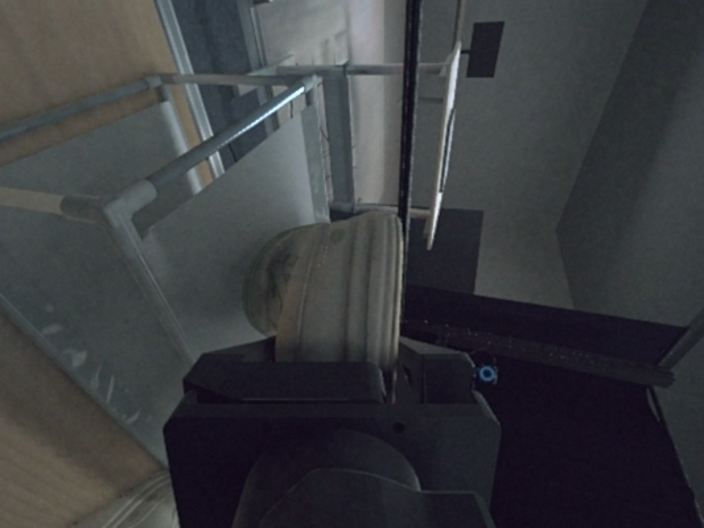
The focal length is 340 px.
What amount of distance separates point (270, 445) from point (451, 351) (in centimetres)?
7.7

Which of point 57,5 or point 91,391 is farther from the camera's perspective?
point 91,391

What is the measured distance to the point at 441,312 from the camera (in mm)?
1814

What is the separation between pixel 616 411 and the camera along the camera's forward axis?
1.59 m

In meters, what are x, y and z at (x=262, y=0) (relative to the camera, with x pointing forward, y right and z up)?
(1.501, -0.396, 1.156)

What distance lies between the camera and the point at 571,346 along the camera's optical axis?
1.70 metres

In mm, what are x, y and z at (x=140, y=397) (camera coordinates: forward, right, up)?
(443, -278, -176)

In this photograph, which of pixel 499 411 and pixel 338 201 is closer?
pixel 499 411

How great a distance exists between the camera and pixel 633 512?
1.27m

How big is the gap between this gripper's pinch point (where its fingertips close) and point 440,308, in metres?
1.66

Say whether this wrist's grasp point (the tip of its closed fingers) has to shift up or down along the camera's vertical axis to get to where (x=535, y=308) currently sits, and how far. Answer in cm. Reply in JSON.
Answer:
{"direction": "down", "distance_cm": 15.7}

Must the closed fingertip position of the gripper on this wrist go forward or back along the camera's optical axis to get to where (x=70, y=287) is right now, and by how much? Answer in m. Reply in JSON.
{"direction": "forward", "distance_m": 0.126}

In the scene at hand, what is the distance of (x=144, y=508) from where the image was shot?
1.426ft

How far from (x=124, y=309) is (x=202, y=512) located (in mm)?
365

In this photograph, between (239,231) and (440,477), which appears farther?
(239,231)

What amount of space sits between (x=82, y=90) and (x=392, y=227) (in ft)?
1.14

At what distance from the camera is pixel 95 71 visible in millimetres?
331

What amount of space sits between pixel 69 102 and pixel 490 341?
5.391ft

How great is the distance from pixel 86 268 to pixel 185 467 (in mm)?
335

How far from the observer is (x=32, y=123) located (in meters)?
0.28

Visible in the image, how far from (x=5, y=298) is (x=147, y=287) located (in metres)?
0.20

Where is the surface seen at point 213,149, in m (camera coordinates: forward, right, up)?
(0.222, -0.091, 0.074)

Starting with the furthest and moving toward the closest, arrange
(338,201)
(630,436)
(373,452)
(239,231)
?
(338,201) → (630,436) → (239,231) → (373,452)

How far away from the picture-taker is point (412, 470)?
107 mm

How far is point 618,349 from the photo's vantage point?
64.50 inches

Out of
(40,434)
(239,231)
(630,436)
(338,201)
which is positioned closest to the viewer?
(239,231)

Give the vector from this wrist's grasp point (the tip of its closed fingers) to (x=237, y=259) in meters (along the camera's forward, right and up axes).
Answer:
(0.068, -0.084, 0.052)
